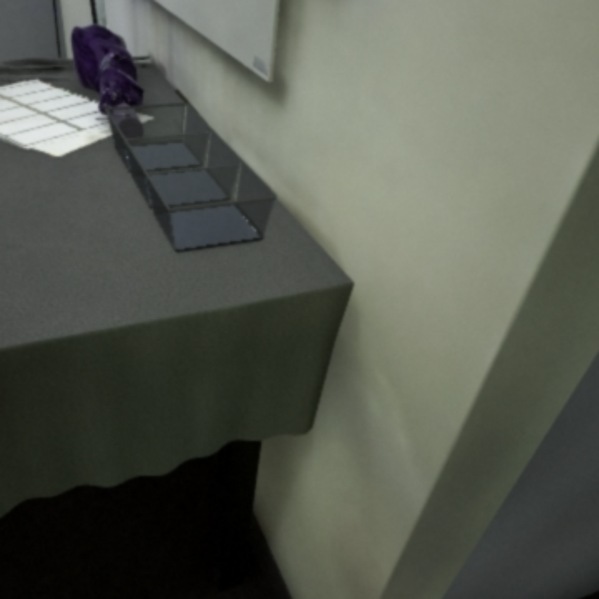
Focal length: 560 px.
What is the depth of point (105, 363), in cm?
53.2
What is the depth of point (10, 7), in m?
2.502
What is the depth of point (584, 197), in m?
0.337
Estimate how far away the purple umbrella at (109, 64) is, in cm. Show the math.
True size: about 10.8 cm
Opposite edges: (76, 75), (132, 58)
Apparent size = sqrt((132 - 76)^2 + (75 - 58)^2) = 59 px
Distance = focal length * true size / apparent size = 560 * 10.8 / 59 = 102.5 cm
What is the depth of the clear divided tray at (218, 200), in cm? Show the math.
True size: about 12.9 cm
Opposite edges: (143, 197), (231, 146)
Apparent size = sqrt((231 - 143)^2 + (197 - 146)^2) = 102 px
Distance = focal length * true size / apparent size = 560 * 12.9 / 102 = 70.8 cm
